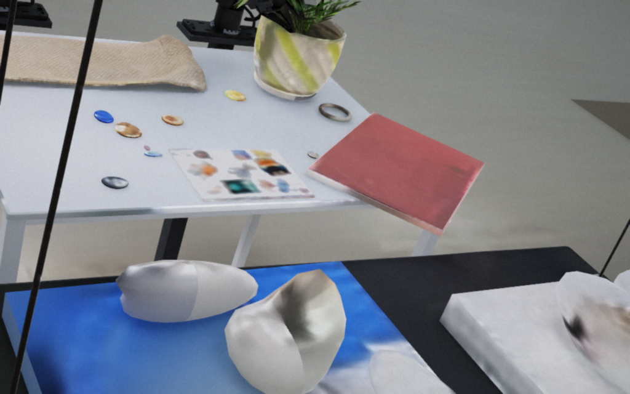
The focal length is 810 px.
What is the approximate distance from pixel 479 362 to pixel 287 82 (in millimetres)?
747

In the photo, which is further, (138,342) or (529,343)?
(529,343)

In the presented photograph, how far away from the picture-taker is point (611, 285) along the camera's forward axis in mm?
1176

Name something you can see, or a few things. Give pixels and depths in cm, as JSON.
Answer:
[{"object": "red notebook", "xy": [402, 181], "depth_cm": 150.4}, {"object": "beige towel", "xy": [168, 64], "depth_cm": 162.3}, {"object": "brown oval disc", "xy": [125, 127], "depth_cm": 138.4}, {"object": "colourful sheet", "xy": [225, 183], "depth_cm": 132.7}, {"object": "ring", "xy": [328, 105], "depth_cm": 172.6}]

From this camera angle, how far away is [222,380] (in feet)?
3.060

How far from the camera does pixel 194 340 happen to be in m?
0.976

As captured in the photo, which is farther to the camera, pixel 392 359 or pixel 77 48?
pixel 77 48

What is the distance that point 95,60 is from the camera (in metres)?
1.562

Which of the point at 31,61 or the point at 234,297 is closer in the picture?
the point at 234,297

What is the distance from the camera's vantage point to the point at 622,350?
1.083m

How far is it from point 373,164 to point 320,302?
61.0 cm

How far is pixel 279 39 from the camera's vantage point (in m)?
1.623

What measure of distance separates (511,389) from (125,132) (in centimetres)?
74.0

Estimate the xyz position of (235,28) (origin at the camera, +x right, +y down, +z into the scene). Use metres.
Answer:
(-0.186, -0.397, 1.915)

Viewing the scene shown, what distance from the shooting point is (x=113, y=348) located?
925 millimetres

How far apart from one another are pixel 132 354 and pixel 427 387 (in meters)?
0.365

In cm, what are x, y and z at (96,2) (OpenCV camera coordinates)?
(-12.1, -10.8, 45.2)

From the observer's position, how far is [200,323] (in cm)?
100.7
